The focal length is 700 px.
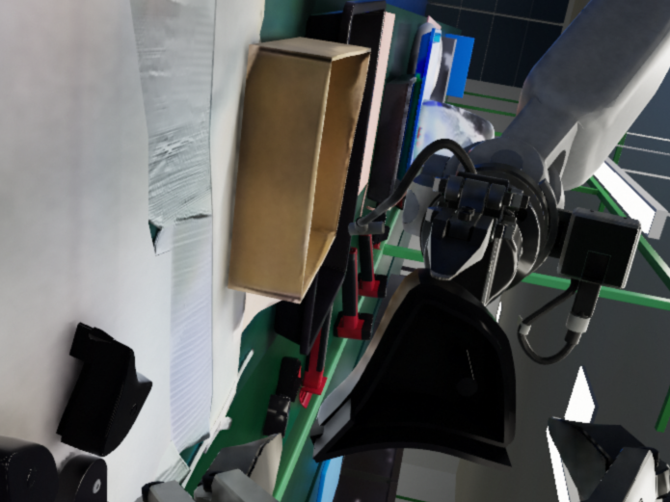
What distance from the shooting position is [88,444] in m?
0.378

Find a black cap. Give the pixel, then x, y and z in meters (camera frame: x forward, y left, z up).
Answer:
(124, 392), at (0.384, 0.115, -0.078)

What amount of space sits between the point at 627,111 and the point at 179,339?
38.9 cm

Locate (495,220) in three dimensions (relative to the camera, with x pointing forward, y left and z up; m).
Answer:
(0.277, -0.064, 0.012)

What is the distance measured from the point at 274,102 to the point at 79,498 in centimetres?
35.2

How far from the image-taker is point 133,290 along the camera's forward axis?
1.494 feet

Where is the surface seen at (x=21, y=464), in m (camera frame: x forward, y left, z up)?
(0.293, 0.132, -0.090)

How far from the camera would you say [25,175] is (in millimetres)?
318

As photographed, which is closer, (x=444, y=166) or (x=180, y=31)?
(x=180, y=31)

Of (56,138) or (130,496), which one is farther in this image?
(130,496)

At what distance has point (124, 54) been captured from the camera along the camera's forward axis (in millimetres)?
390

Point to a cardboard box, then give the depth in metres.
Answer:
[281, 189], 0.625 metres

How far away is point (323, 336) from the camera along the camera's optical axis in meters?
1.356

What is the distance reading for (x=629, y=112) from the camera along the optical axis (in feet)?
1.755

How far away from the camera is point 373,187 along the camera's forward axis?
1.809 metres

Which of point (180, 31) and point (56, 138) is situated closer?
point (56, 138)

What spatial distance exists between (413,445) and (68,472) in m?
0.256

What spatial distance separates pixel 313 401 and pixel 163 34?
3.810ft

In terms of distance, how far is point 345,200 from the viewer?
114.4cm
